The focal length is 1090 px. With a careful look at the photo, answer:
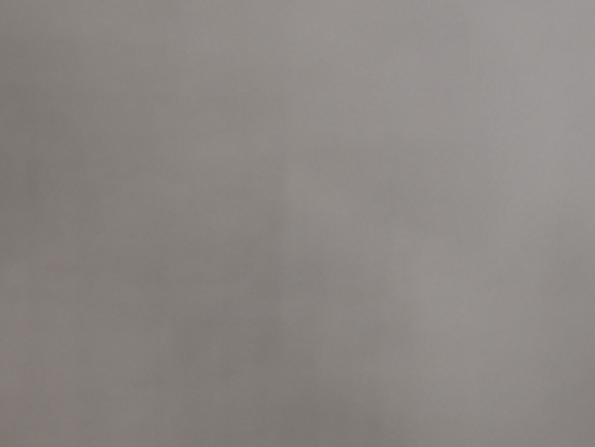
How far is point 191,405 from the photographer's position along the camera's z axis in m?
0.133

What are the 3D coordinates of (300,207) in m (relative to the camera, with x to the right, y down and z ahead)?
(0.000, -0.002, 0.126)

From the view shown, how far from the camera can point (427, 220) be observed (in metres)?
0.128

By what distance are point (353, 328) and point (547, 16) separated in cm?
4.2

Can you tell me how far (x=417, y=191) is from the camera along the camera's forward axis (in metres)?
0.127

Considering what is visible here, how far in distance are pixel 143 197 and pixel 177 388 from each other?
2.5 cm

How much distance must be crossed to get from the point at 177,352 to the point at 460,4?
0.172 ft

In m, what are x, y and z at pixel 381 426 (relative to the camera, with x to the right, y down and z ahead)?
(0.011, 0.025, 0.136)

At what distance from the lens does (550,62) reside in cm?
12.3

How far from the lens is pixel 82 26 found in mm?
118

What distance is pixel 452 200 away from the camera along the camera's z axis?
0.127 m

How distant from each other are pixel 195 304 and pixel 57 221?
1.9 centimetres

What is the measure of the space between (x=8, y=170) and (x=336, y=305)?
4.2 centimetres

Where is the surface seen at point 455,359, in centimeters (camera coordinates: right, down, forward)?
(1.9, 1.7, 13.4)

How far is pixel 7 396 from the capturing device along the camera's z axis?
132 millimetres

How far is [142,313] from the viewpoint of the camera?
129 mm

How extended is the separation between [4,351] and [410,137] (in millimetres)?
55

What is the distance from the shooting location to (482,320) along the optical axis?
13.2cm
